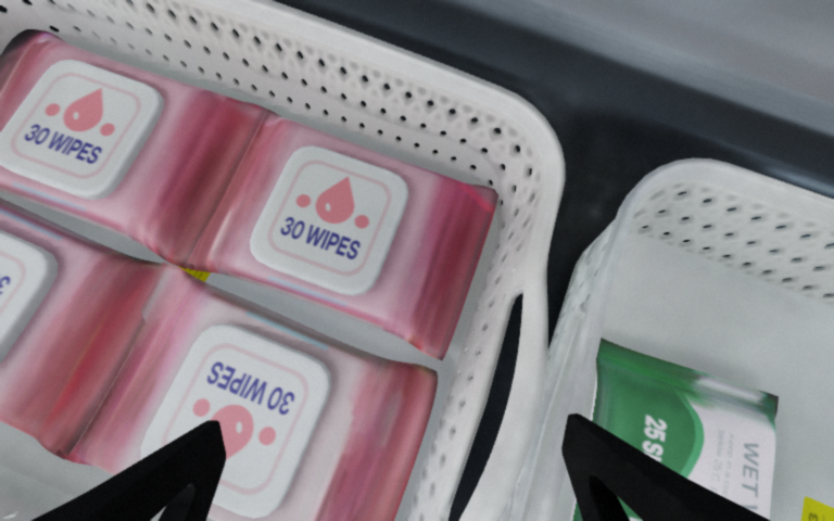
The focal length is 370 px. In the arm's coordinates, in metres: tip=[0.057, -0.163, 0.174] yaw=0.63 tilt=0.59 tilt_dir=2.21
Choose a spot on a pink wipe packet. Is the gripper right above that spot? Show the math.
Pink wipe packet: pixel (73, 157)
Where the gripper would land: (399, 399)
Gap right in the image: about -0.167 m
Gap up in the image: about 0.121 m
Image right, in the arm's axes = (cos(yaw), sin(yaw)) = (cos(0.63), sin(0.63)) = (0.808, 0.589)
Image up, in the arm's axes = (-sin(yaw), cos(yaw)) = (-0.589, 0.808)
Move = gap right * image right + gap up * image up = -0.167 * (0.808, 0.589) + 0.121 * (-0.589, 0.808) = (-0.206, -0.001) m
New position = tip + move = (0.057, -0.163) + (-0.206, -0.001) = (-0.149, -0.164) m
Distance to move = sqrt((-0.206)^2 + (-0.001)^2) = 0.206 m
Lined up (within 0.02 m)? 0.206 >= 0.02, so no
